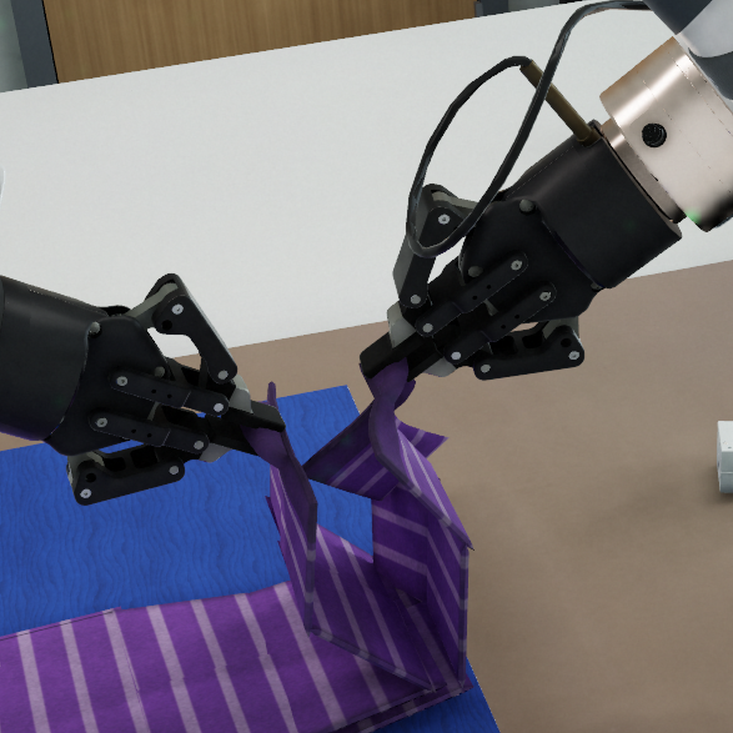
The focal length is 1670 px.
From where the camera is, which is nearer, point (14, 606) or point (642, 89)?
point (642, 89)

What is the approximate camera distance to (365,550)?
1.055 metres

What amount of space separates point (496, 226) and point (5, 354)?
0.818ft

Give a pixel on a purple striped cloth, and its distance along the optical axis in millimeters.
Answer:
(387,647), 909 millimeters

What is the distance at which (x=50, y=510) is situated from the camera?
112.4 cm

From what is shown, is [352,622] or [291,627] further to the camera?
[291,627]

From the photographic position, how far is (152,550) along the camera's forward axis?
1.074 meters

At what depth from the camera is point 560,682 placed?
1.079 metres

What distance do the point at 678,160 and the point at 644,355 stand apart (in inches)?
25.36

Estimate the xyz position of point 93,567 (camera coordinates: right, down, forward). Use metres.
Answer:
(-0.175, 0.129, 1.063)

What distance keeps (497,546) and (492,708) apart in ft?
0.568

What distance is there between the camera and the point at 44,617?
1.022m

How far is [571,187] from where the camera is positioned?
81.8cm

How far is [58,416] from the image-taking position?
0.806 metres

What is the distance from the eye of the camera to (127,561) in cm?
106.6

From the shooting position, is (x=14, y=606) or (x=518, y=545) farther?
(x=518, y=545)

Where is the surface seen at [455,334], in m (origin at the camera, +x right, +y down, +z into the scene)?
(0.047, -0.017, 0.881)

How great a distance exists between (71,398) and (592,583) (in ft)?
1.605
